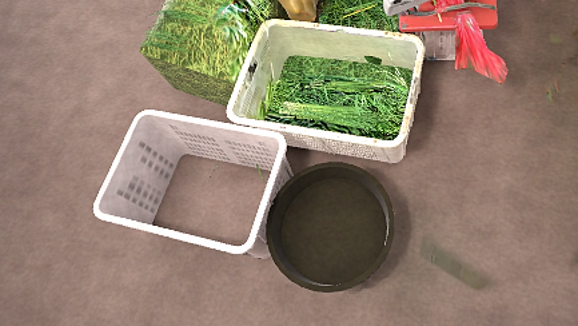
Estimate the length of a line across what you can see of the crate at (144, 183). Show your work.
True size ≈ 45.2 cm
Edges: (180, 240), (210, 120)
Apparent size = √((210 - 180)² + (240 - 120)²) = 124 px
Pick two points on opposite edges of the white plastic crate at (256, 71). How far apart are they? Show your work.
True size ≈ 69.5 cm
Edges: (239, 74), (416, 100)
Apparent size = √((416 - 239)² + (100 - 74)²) = 179 px
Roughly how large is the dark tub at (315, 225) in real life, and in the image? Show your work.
True size ≈ 45.7 cm
Edges: (330, 161), (330, 292)
Apparent size = 292 - 161 = 131 px
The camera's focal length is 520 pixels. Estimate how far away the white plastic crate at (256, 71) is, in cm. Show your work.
Depth = focal length · true size / apparent size = 520 · 69.5 / 179 = 201.9 cm
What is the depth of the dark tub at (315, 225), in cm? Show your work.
Depth = focal length · true size / apparent size = 520 · 45.7 / 131 = 181.4 cm
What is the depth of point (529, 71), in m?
2.230
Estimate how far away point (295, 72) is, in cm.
225.9
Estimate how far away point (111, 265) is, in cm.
214.9
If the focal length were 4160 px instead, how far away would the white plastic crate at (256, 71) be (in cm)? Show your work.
Depth = focal length · true size / apparent size = 4160 · 69.5 / 179 = 1615.2 cm
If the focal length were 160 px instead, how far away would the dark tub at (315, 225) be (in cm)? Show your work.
Depth = focal length · true size / apparent size = 160 · 45.7 / 131 = 55.8 cm
